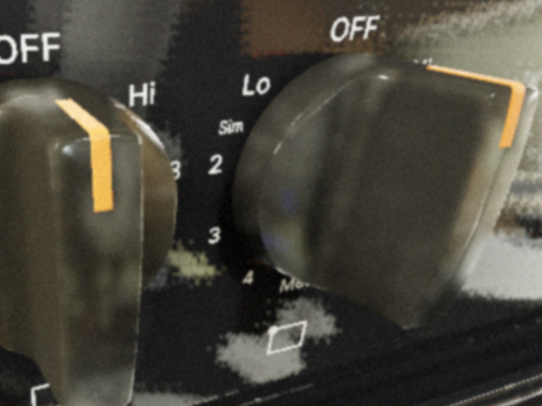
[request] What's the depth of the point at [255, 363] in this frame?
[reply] Depth: 15 cm.
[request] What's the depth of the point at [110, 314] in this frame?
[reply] Depth: 6 cm.
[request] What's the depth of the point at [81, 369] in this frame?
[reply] Depth: 6 cm.
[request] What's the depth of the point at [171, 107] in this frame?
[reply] Depth: 10 cm.
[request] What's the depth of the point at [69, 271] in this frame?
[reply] Depth: 6 cm.
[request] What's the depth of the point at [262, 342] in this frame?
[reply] Depth: 15 cm.
